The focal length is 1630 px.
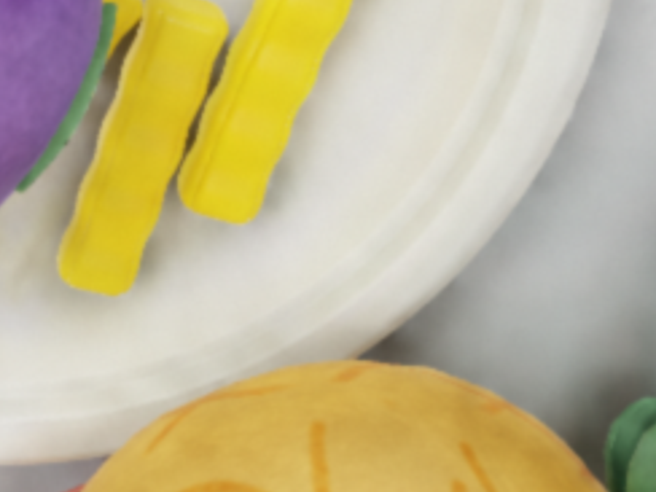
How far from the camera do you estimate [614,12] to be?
0.28 meters

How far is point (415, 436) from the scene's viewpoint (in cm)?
24.4

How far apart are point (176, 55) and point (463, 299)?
0.08 meters

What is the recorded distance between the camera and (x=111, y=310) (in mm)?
277

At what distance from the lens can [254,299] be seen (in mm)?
274

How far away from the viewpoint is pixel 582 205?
11.61 inches

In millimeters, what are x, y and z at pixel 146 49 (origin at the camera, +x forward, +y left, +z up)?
(248, 28, 30)

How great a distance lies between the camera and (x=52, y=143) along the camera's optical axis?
0.21m

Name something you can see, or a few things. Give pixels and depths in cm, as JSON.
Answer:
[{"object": "toy fry", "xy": [232, 165], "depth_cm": 26.0}]

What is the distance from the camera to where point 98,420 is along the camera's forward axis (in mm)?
272

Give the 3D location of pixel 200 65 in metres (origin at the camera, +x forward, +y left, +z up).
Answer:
(0.250, 0.020, 0.028)

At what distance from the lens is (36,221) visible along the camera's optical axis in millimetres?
270
